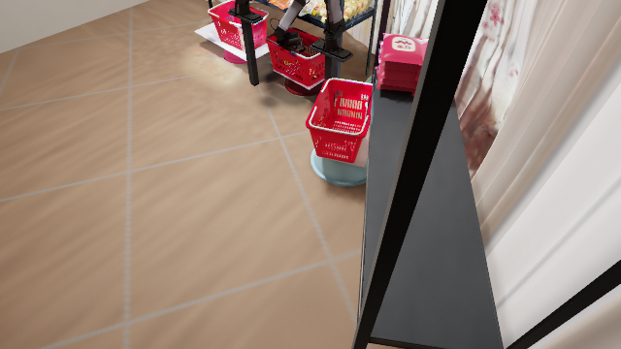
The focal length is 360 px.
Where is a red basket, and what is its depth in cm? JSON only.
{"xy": [330, 136], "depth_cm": 151.3}
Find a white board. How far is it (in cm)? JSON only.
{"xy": [211, 29], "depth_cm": 258.2}
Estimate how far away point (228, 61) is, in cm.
252.4
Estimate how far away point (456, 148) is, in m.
1.268
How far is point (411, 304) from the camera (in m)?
0.890
